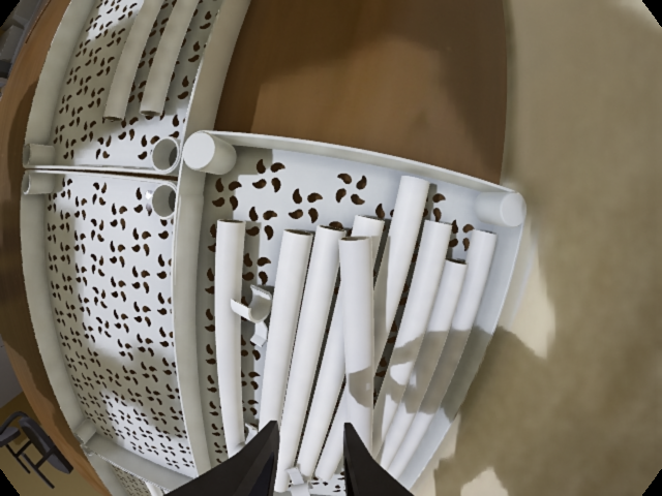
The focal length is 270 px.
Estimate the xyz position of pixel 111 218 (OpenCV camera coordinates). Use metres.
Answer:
(-0.169, -0.023, 0.163)

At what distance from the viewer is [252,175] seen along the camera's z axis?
0.520ft

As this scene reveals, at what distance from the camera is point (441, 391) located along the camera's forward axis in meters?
0.168

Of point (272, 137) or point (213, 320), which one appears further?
point (213, 320)

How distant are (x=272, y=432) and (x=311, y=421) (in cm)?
9.7

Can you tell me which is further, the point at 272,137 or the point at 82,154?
the point at 82,154

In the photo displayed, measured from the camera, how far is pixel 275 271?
16.9cm

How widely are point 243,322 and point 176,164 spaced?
110 mm

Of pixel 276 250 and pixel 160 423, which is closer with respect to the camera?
pixel 276 250

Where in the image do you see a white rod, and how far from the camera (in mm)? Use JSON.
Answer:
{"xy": [354, 338], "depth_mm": 143}

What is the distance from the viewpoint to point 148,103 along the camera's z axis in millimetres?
134

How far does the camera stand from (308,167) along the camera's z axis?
158 mm

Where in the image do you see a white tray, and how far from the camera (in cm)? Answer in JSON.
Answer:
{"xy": [110, 465], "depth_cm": 22.9}

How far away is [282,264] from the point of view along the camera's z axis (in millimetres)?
153

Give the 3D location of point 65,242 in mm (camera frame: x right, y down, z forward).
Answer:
(-241, -5, 166)

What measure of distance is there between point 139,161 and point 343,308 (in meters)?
0.172

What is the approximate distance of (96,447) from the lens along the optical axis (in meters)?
0.188

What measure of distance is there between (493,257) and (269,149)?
0.525ft

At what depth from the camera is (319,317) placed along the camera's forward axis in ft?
0.518
